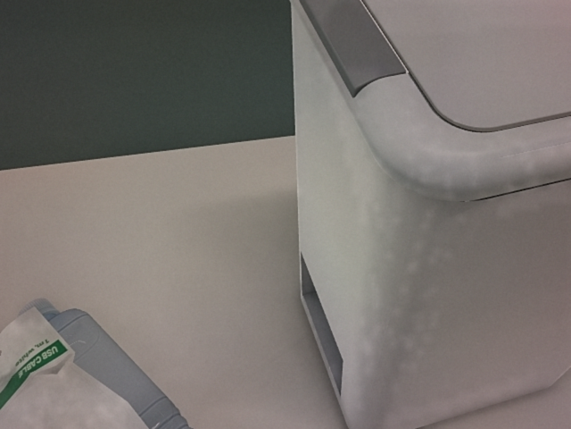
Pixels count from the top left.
Input: Which is closer to the camera if you compare the blue water bottle at (98, 361) and the surface at (536, 58)?
Output: surface at (536, 58)
Input: Which is closer to the camera if you compare the surface at (170, 262) and the surface at (366, 139)?
Output: surface at (366, 139)
Input: Which is closer to the camera if you compare the surface at (126, 222) and the surface at (316, 248)?
Output: surface at (316, 248)
Input: Which is closer to the camera if you compare the surface at (389, 314) and the surface at (14, 119)?
Output: surface at (389, 314)
